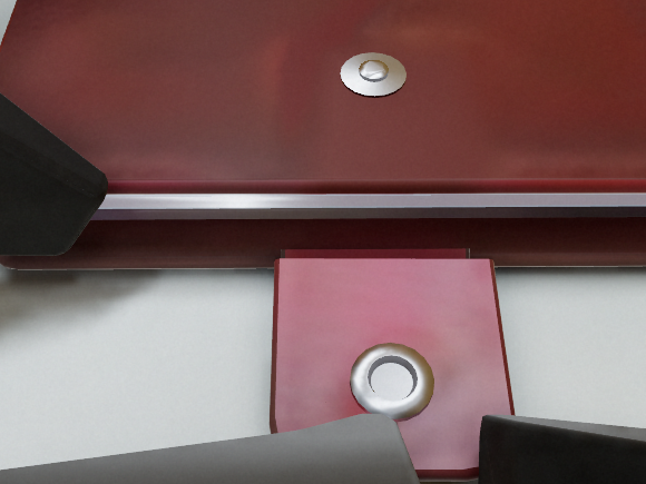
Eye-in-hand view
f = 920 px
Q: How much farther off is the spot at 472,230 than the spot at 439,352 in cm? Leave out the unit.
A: 3
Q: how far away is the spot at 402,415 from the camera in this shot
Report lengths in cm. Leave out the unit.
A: 9
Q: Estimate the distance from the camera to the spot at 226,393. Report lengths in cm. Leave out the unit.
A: 12
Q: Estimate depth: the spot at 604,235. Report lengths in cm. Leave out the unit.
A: 13
